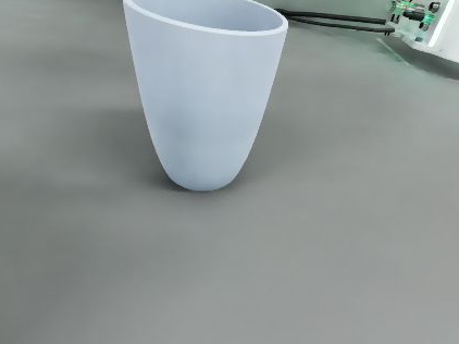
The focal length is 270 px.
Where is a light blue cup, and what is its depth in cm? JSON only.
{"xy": [205, 62], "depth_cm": 11.1}
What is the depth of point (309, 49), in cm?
46.5
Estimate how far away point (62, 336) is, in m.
0.11
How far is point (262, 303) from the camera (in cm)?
13.5
